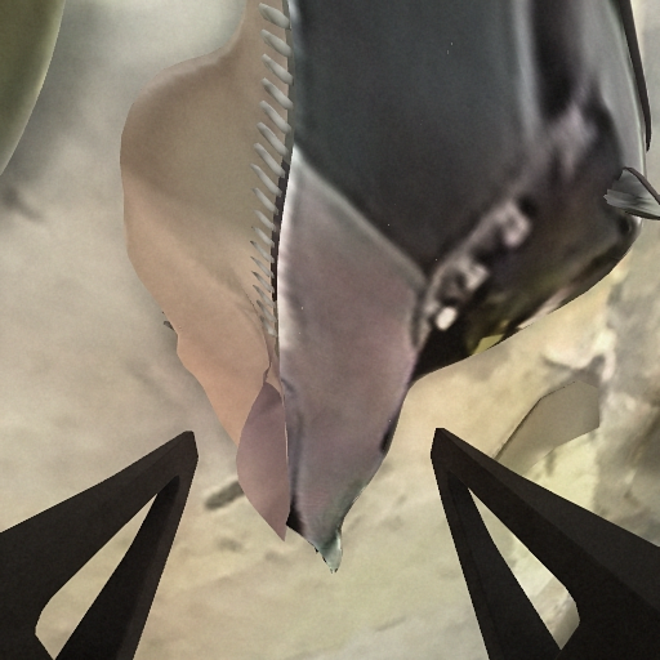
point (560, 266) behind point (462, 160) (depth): 3.4 cm
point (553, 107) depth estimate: 8.5 cm
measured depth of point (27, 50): 7.1 cm
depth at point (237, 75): 8.3 cm
